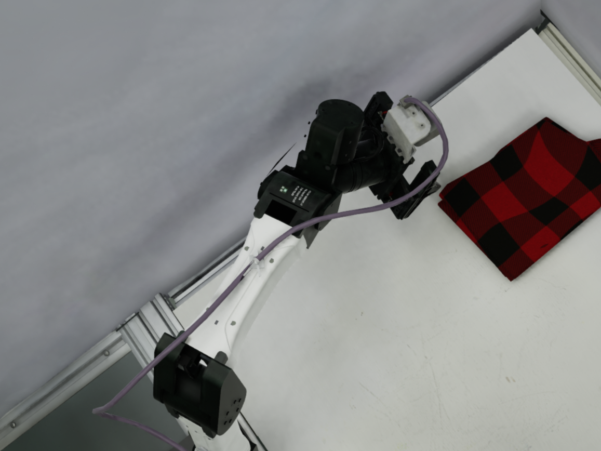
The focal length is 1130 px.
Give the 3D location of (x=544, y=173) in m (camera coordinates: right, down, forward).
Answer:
(0.344, -0.073, 1.593)

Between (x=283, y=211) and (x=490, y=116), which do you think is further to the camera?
(x=490, y=116)

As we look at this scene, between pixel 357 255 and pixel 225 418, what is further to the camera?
pixel 357 255

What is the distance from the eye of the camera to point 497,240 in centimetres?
160.2

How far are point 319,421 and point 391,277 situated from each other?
9.35 inches

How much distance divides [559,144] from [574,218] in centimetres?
10.6

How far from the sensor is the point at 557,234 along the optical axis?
5.228 feet

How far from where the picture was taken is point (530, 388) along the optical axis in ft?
5.22

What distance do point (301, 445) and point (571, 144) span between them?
58.4 cm

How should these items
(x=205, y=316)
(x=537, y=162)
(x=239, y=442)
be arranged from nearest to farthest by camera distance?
(x=205, y=316) → (x=239, y=442) → (x=537, y=162)

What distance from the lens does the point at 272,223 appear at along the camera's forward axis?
1310 millimetres

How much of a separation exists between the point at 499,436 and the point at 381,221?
355 mm

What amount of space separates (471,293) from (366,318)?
15.8 centimetres

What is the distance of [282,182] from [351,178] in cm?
10.4

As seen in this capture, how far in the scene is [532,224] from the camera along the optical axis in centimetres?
159.6

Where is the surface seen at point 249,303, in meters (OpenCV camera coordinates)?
(-0.058, 0.089, 1.280)

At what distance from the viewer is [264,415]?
1.68 meters

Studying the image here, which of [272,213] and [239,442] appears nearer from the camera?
[272,213]

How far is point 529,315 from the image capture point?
1.61 meters

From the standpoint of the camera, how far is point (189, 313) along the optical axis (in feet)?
5.70

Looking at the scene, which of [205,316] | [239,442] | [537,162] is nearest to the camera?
[205,316]

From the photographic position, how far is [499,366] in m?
1.61

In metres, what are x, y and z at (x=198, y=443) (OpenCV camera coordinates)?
(-0.130, 0.279, 1.439)
